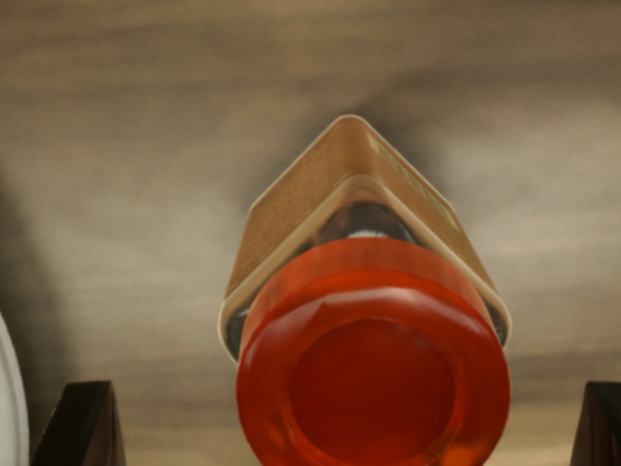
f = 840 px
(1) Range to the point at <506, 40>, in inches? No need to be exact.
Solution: 9 in, roughly.
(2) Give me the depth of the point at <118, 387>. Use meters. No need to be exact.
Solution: That's 0.25 m.
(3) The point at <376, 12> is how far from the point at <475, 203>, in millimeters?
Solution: The distance is about 58 mm.
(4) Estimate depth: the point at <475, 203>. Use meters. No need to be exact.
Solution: Approximately 0.23 m.
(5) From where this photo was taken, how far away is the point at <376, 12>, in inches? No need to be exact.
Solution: 9 in, roughly.
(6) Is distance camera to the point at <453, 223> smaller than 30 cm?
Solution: Yes
